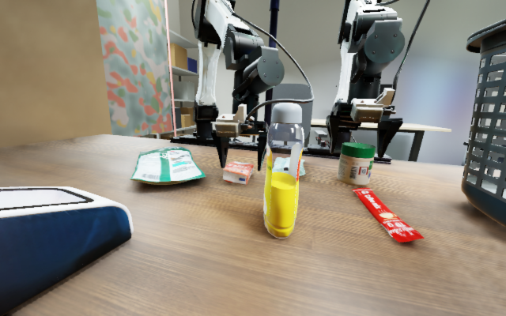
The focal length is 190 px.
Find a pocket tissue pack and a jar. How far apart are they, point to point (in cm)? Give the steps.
Pocket tissue pack: at (232, 171), depth: about 39.3 cm
Jar: at (354, 167), depth: about 40.0 cm
Gap across the image: about 25.1 cm
Depth gap = 40.0 - 39.3 = 0.7 cm
Distance = sqrt(gap across the image^2 + depth gap^2) = sqrt(25.1^2 + 0.7^2) = 25.1 cm
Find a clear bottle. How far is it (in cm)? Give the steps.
Position in the image: (285, 157)
Edges: (279, 238), (286, 124)
Size in pixels = sqrt((286 - 279)^2 + (238 - 124)^2) = 114 px
Real size: about 13.7 cm
Distance = focal length * real size / size in pixels = 190 * 13.7 / 114 = 22.8 cm
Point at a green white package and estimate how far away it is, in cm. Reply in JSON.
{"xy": [152, 164], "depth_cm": 47.3}
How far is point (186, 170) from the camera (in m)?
0.428
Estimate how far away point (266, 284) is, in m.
0.180
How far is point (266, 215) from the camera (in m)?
0.247
